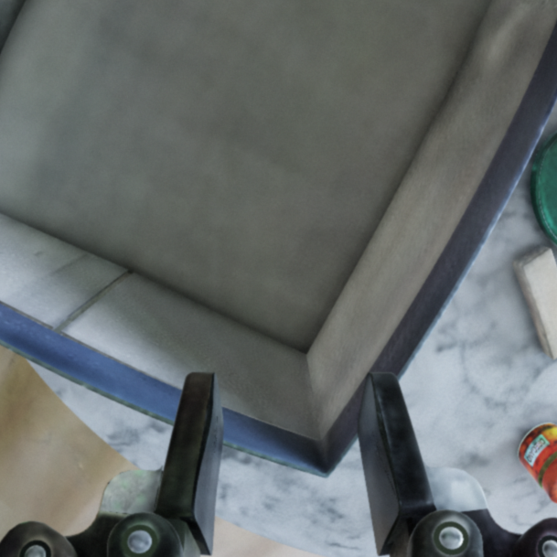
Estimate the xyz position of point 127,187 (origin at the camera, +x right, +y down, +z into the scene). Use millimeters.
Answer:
(-87, -54, 232)

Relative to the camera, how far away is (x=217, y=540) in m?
1.21

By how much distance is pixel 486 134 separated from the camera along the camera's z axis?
0.16 metres

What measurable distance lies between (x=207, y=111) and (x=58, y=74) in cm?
9.8

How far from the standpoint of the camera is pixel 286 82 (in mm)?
220

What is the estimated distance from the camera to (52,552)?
51mm

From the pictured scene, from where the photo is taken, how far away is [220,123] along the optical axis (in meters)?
0.23

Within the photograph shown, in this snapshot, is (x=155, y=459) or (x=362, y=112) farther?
(x=155, y=459)

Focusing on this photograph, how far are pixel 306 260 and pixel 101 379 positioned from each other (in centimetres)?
13.8

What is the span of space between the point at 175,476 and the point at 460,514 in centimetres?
5.1

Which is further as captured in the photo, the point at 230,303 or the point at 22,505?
the point at 22,505

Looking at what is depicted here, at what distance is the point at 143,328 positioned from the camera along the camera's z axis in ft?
0.62

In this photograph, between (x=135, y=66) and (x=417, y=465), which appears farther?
(x=135, y=66)

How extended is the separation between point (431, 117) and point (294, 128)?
0.08 m

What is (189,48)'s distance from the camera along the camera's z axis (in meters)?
0.21

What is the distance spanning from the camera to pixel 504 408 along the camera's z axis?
272 mm

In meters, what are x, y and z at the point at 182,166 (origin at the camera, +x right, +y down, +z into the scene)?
(-0.054, -0.064, 0.230)
